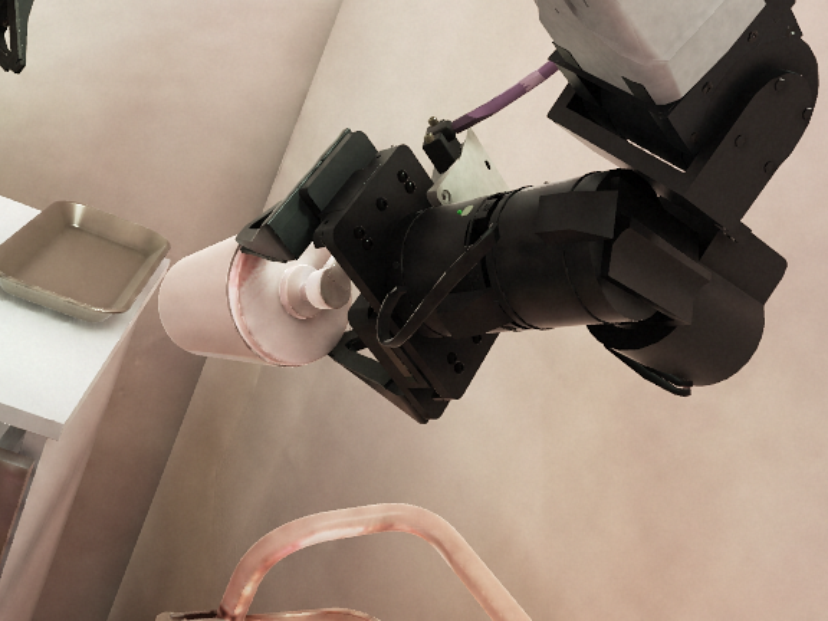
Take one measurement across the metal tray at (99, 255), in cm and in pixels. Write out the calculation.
Physical size ≈ 11.8 cm
Opposite edges: (11, 235), (145, 285)
Size in the image = √((145 - 11)² + (285 - 235)²) = 143 px
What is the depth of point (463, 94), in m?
0.895
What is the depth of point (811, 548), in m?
0.530
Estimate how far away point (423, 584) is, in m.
0.814
